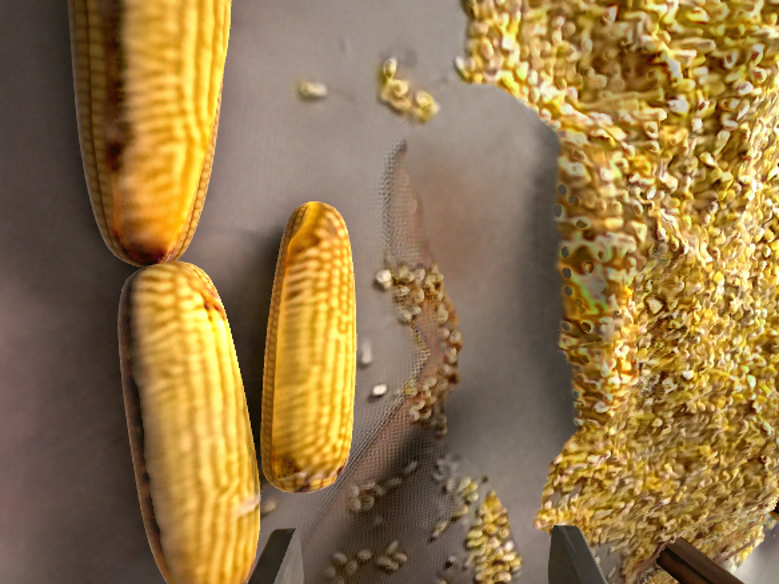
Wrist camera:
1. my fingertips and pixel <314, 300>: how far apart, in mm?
130 millimetres.
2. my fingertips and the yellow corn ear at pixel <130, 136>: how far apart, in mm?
184 millimetres.
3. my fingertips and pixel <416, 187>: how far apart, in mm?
208 millimetres.
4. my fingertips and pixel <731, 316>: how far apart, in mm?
377 millimetres.
